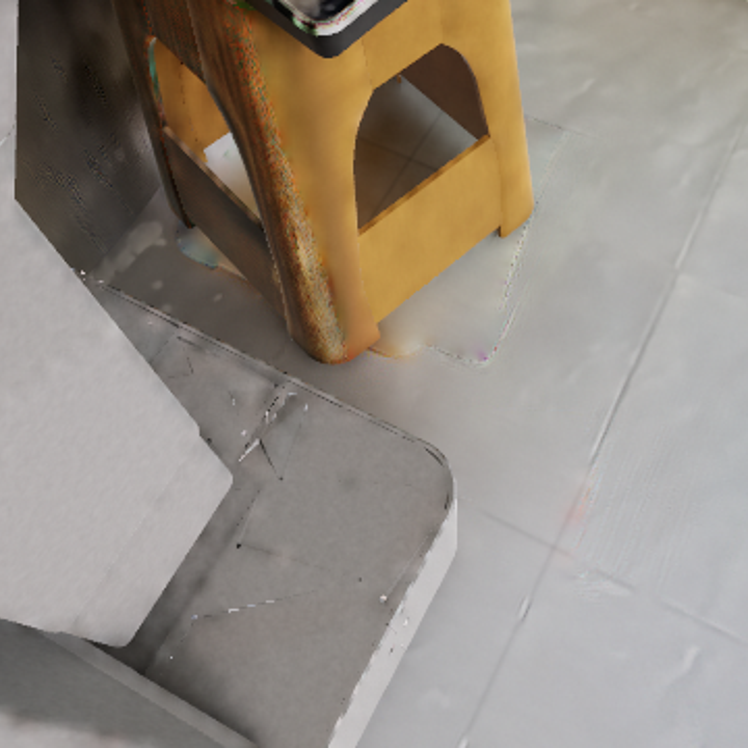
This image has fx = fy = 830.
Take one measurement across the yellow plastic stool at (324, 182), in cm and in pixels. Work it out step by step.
Physical size ≈ 45.8 cm
Endpoints: (162, 182), (531, 182)
Size in the image = 531 − 162 = 369 px
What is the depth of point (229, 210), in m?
0.926
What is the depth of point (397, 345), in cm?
103.3
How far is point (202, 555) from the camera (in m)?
0.694
